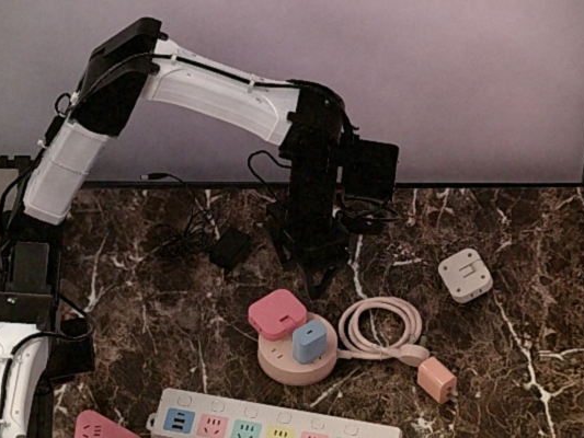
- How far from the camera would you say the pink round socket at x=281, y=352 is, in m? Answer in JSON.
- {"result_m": 3.11}
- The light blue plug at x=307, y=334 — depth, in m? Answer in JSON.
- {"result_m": 3.08}
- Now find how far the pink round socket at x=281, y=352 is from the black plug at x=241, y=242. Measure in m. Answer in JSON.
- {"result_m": 0.19}
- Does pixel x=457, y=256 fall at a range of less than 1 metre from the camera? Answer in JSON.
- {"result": false}
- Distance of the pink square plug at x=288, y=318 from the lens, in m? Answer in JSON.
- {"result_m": 3.13}
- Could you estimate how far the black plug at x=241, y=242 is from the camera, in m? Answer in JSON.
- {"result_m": 3.23}
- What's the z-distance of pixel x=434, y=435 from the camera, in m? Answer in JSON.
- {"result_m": 3.07}
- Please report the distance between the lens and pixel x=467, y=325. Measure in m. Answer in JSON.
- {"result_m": 3.18}
